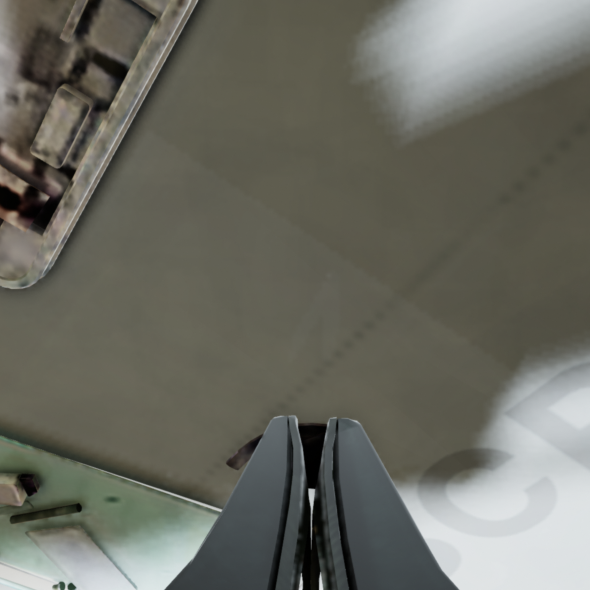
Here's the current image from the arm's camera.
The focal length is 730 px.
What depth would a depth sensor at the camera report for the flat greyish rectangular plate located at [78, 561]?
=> The camera is 178 millimetres from the flat greyish rectangular plate located at [78, 561].
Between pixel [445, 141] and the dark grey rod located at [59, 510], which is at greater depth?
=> The dark grey rod located at [59, 510] is the more distant one.
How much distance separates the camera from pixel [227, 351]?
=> 137 millimetres.
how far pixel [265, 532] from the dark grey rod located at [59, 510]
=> approx 113 millimetres
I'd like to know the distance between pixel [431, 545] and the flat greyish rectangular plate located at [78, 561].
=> Looks like 85 millimetres.
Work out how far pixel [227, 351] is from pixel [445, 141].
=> Somewhere around 56 millimetres.
